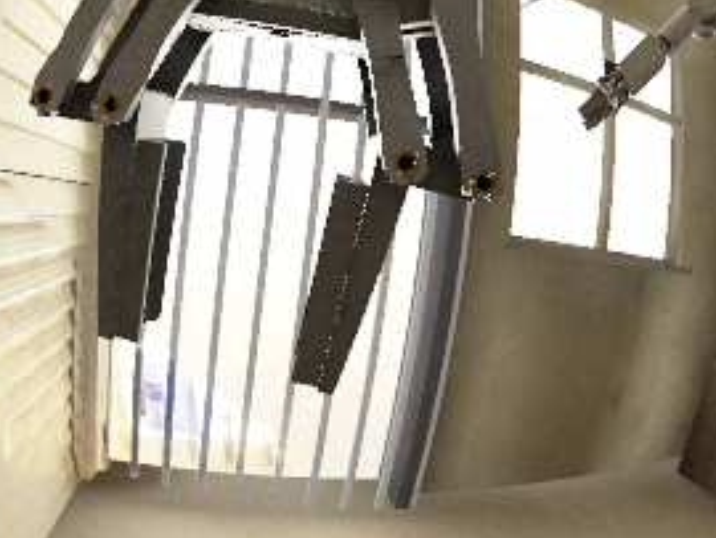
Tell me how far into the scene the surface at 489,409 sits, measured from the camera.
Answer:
170.6 cm
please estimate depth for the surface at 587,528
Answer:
147.8 cm
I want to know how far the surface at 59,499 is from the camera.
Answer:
110.8 cm
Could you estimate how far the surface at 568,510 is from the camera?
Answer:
161.1 cm
